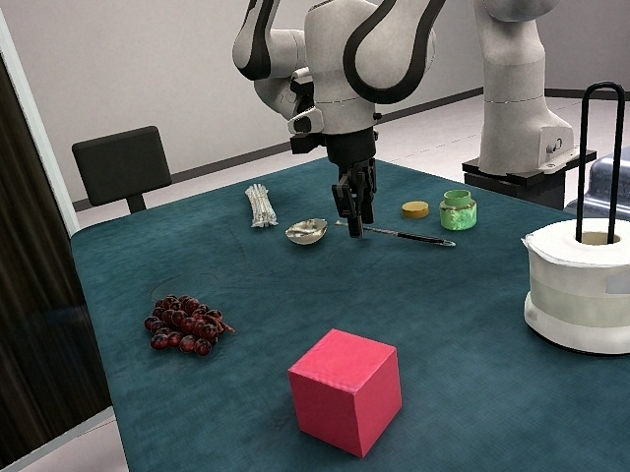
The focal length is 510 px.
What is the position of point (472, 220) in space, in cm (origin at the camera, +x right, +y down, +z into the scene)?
(25.4, -2.5, 82.3)

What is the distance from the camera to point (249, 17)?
0.989 meters

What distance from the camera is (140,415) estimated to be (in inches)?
21.08

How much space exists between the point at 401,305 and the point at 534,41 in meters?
0.613

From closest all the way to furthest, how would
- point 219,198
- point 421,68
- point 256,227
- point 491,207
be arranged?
point 421,68, point 491,207, point 256,227, point 219,198

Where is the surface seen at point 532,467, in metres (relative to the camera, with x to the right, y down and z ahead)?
(0.173, 0.185, 0.406)

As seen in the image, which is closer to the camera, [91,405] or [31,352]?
[31,352]

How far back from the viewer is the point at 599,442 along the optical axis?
16.48 inches

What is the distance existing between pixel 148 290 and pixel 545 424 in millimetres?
592

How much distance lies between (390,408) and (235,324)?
0.271 metres

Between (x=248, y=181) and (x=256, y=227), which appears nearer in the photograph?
(x=256, y=227)

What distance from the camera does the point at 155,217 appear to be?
1129mm

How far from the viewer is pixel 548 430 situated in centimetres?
43.7

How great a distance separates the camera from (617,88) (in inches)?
17.57

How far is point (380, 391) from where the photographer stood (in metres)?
0.447

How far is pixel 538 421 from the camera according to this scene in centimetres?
44.8

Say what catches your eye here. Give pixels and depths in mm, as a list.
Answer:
- chair [111, 164]: 1547 mm
- black wire paper towel stand [584, 104]: 465 mm
- pink block [339, 407]: 429 mm
- ladle [307, 230]: 899 mm
- green jar [457, 218]: 817 mm

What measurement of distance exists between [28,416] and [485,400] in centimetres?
135.6
